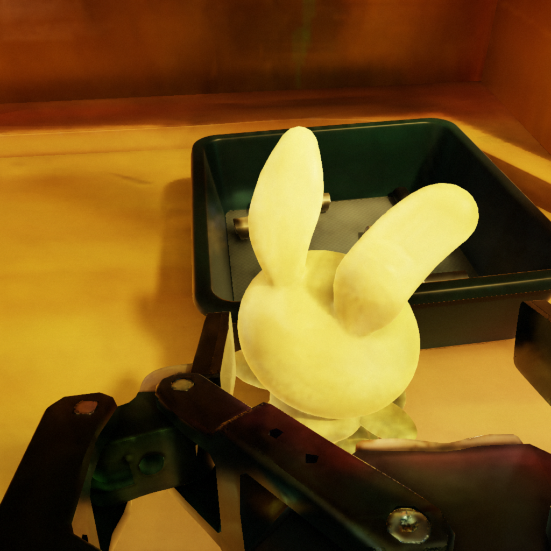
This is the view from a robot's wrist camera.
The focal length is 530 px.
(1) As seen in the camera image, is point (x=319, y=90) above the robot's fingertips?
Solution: Yes
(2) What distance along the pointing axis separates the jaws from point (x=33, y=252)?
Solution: 17.0 cm
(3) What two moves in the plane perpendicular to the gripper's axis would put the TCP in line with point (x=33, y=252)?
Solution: 18.0 cm left, then 3.1 cm down
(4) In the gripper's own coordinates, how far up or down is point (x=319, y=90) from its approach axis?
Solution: 6.2 cm up
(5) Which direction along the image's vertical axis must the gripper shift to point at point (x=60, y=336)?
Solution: Down
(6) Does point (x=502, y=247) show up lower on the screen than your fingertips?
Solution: No
